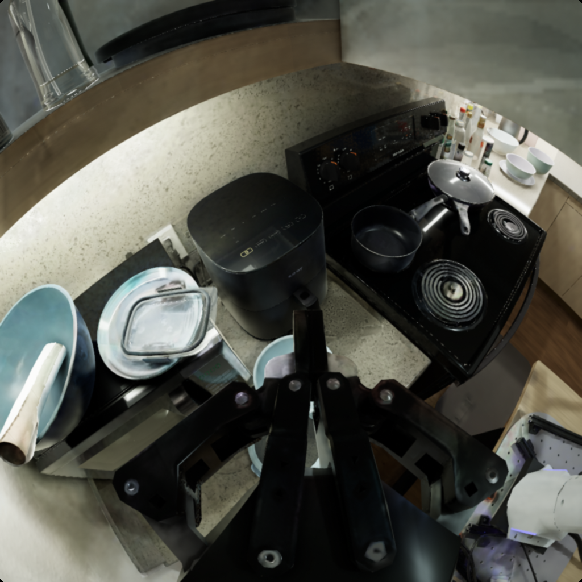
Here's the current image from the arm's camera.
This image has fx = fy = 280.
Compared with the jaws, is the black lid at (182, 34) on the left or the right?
left

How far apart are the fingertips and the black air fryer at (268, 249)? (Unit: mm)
385 mm

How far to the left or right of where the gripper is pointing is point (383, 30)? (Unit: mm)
right: 101 mm

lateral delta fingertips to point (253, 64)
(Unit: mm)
left: 50 mm

